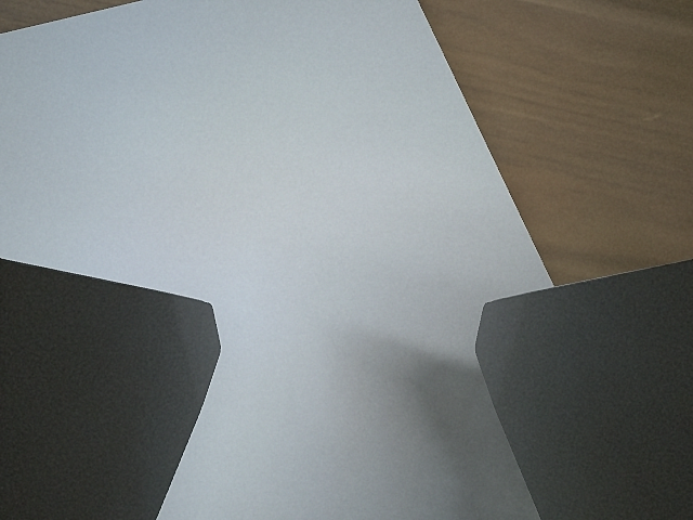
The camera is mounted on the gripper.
(1) I'd like the distance from the camera to the spot at (x=601, y=117). Give it in millimeters. Leave out the unit.
Solution: 171
(2) Estimate how far from the lens the spot at (x=334, y=519) is. Give it in millimeters. Leave out the unit.
Solution: 126
(3) At what distance from the camera does the spot at (x=381, y=323) appear? Give it in millimeters. Leave out the unit.
Solution: 143
